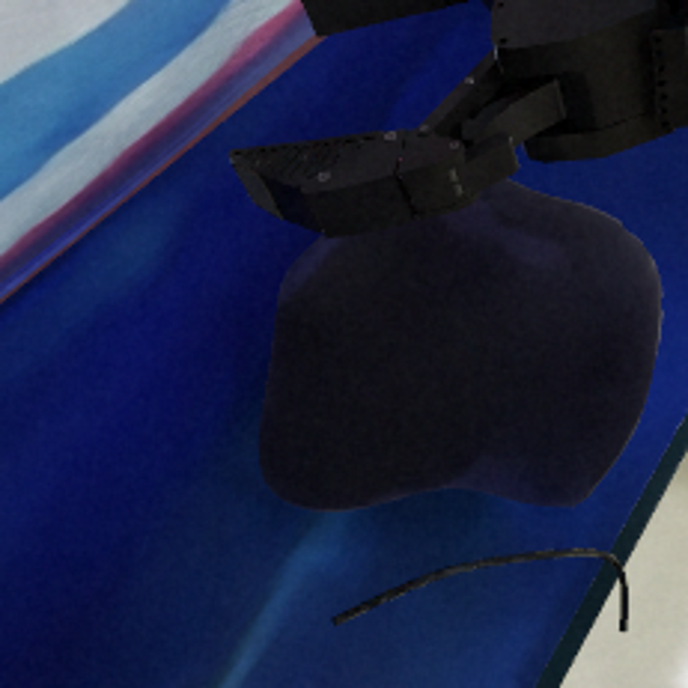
(1) Estimate depth: the surface at 326,218. (Unit: inches) Return JSON.
Solution: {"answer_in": 13.5}
(2) What is the distance between the surface at 537,153 and the surface at 326,218, measured point to point in inches? Return JSON.
Solution: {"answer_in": 3.3}
(3) Hey, which is nearer the camera, the surface at 537,153 or the surface at 376,284? Return JSON.
Solution: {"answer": "surface at 537,153"}
(4) Estimate the real-world distance between the surface at 376,284 and the surface at 546,269. (Unit: inches) Return JSON.
Solution: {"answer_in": 3.6}
(5) If I'm looking through this camera, how far away is the surface at 546,269 in inches? Return JSON.
Solution: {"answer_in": 20.5}
(6) How far are the surface at 344,495 and the surface at 445,352 from each other in inches? Return JSON.
Solution: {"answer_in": 3.8}
